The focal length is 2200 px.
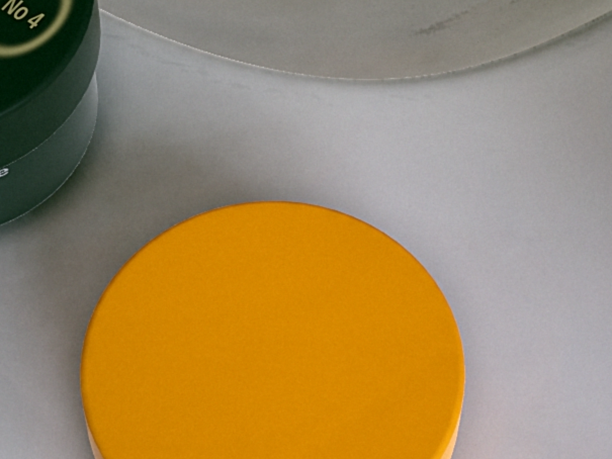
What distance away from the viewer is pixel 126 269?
0.431 m

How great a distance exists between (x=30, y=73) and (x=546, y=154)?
120 mm

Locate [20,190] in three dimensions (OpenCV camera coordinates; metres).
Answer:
(-0.061, -0.008, 0.473)

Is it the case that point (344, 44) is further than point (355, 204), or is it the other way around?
point (344, 44)

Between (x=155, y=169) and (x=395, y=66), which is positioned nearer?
(x=155, y=169)

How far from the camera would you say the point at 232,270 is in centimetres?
43.1

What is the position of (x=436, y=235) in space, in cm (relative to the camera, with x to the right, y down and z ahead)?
(2.9, 0.1, 48.3)

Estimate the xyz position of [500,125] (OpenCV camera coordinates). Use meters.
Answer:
(0.044, -0.023, 0.497)

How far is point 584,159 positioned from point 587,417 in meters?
0.063

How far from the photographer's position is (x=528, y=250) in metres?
0.481

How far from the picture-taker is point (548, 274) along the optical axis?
0.478 metres

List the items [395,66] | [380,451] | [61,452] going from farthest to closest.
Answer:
[395,66], [61,452], [380,451]

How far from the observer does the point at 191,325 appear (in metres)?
0.425

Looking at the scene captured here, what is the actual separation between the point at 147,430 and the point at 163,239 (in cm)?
4.1

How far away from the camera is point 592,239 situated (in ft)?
1.582

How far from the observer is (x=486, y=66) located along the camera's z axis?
19.93 inches

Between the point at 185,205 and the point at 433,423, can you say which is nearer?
the point at 433,423

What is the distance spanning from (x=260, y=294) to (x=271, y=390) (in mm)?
21

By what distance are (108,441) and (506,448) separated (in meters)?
0.091

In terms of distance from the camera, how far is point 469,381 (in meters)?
0.465

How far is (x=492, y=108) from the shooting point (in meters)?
0.499

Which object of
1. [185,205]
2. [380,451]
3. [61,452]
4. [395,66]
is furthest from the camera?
[395,66]
